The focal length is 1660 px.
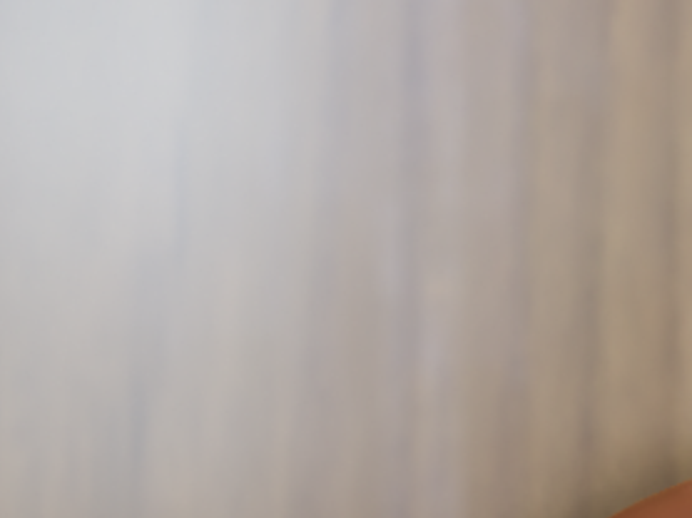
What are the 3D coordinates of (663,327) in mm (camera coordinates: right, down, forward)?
(29, 6, 151)

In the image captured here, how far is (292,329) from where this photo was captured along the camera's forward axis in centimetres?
14.9

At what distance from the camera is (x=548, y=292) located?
150 mm

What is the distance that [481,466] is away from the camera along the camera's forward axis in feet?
0.49

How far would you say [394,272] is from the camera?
150mm

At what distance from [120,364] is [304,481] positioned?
1.9cm

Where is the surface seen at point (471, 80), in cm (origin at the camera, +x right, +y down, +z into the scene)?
(1.1, -1.6, 15.1)

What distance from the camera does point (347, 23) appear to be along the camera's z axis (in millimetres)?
151

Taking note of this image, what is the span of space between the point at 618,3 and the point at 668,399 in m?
0.04

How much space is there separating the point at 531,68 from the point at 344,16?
0.02 m

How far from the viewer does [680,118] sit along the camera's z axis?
0.15 m

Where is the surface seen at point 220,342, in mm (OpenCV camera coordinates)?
(-11, 7, 148)

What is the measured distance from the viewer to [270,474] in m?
0.15

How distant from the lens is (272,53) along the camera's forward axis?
0.15 meters

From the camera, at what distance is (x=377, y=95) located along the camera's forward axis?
150mm
